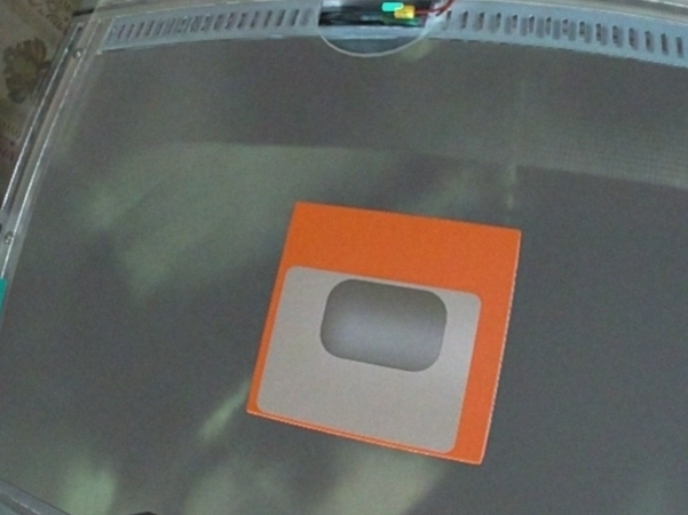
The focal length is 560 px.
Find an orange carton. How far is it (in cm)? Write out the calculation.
Position in the image: (392, 337)
Edge pixels: (271, 301), (503, 347)
Size in the image = sqrt((503 - 271)^2 + (347 - 301)^2) = 237 px
Physical size: about 11.3 cm
Depth = focal length * physical size / size in the image = 560 * 11.3 / 237 = 26.7 cm
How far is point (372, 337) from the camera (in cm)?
25.7
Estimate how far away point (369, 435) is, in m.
0.247
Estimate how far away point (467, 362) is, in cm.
24.5
